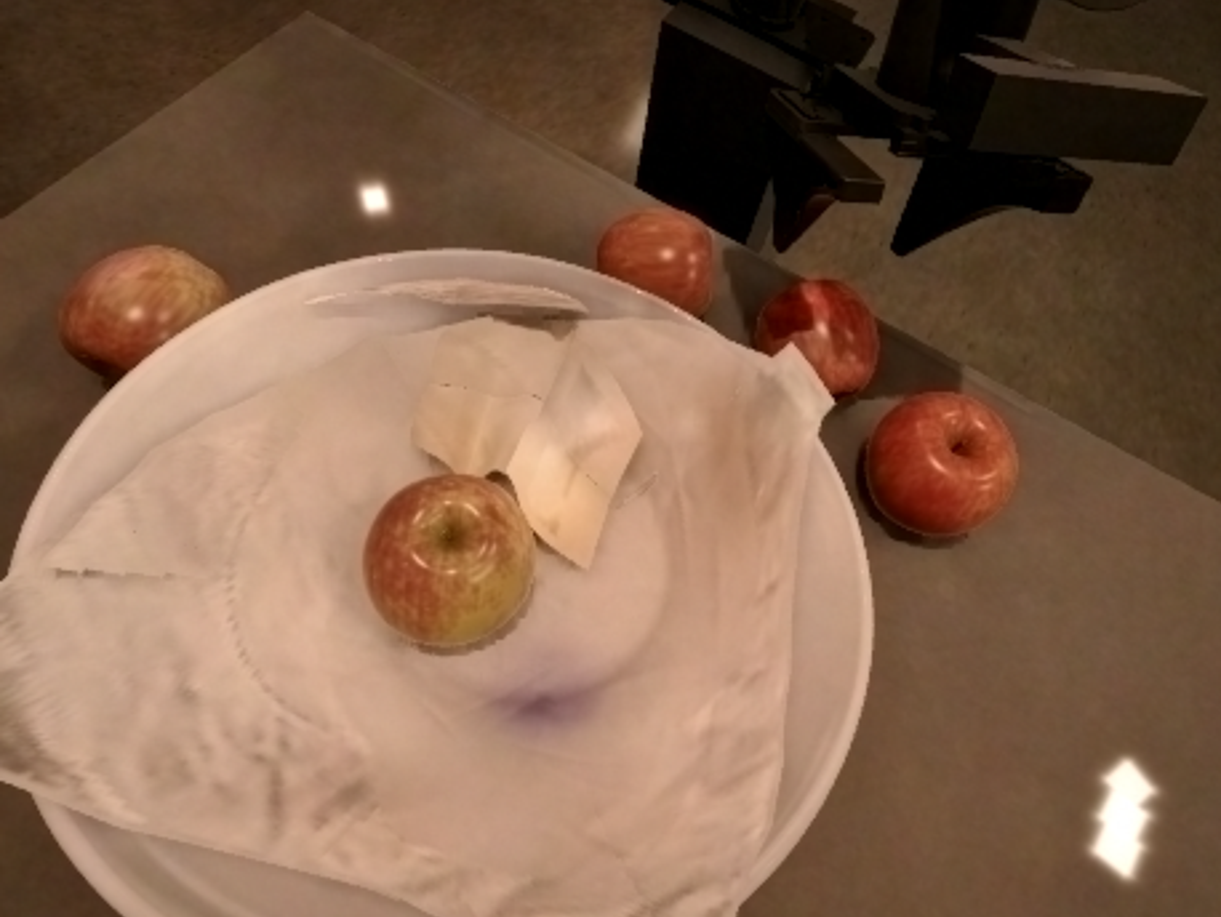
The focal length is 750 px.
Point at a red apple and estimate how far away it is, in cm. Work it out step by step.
Pixel: (921, 483)
Endpoints: (867, 463), (1017, 463)
Apparent span = 1017 - 867 = 150 px
Actual span ~ 8.2 cm
Depth = focal length * actual span / apparent span = 750 * 8.2 / 150 = 41.0 cm
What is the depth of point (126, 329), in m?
0.373
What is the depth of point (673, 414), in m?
0.415
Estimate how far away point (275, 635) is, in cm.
31.0
